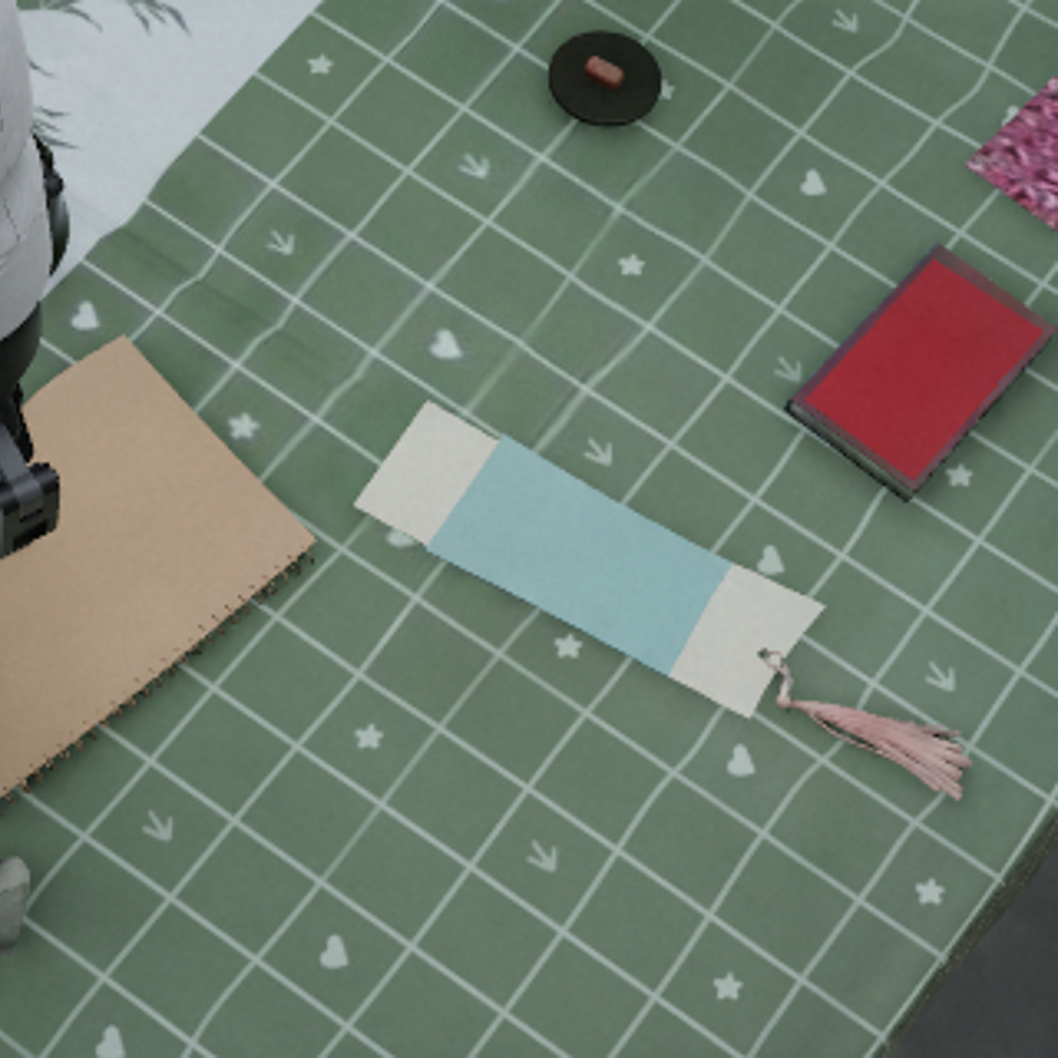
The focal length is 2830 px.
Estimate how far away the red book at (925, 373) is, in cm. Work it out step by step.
Actual size ≈ 7.2 cm
Opposite edges: (865, 320), (978, 419)
Size in pixels = √((978 − 865)² + (419 − 320)²) = 150 px
Distance = focal length × actual size / size in pixels = 2830 × 7.2 / 150 = 135.8 cm
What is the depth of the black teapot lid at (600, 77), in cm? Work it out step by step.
Actual size ≈ 5.7 cm
Opposite edges: (548, 77), (660, 77)
Size in pixels = 660 − 548 = 112 px
Distance = focal length × actual size / size in pixels = 2830 × 5.7 / 112 = 144.0 cm
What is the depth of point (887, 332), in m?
1.376
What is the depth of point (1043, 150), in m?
1.440
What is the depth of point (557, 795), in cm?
127.6
